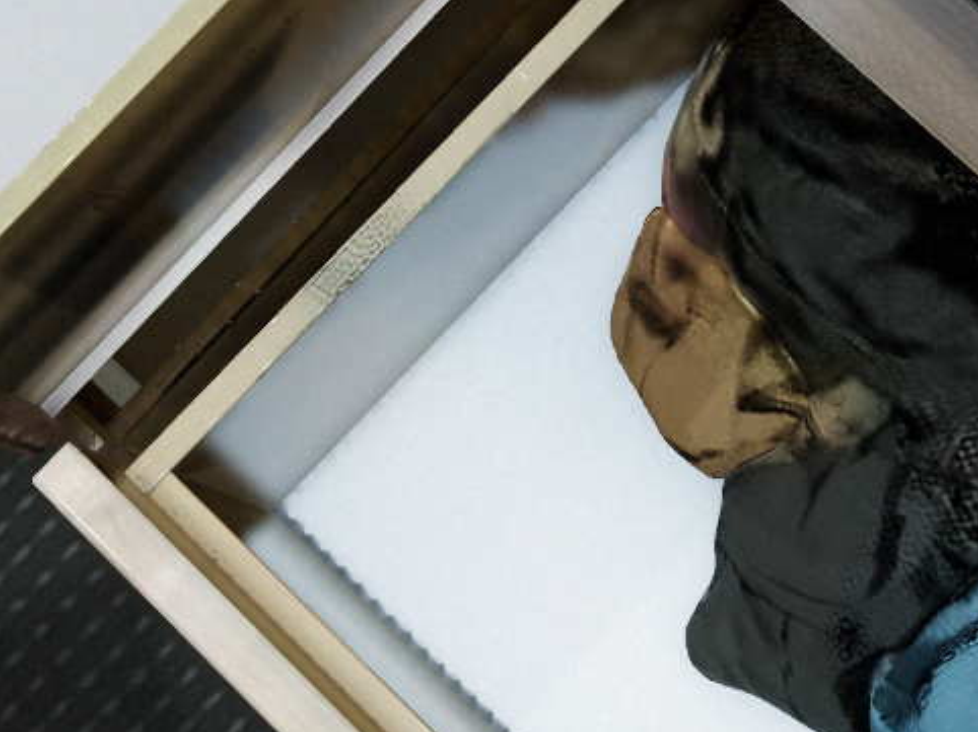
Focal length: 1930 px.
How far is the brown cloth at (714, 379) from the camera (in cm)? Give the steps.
Physical span ≈ 10.0 cm
Opposite edges: (627, 266), (770, 452)
Apparent span = √((770 − 627)² + (452 − 266)²) = 235 px
Depth = focal length × physical span / apparent span = 1930 × 10.0 / 235 = 82.1 cm
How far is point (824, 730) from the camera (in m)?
0.750
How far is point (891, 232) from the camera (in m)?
0.739
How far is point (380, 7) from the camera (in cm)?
83.2
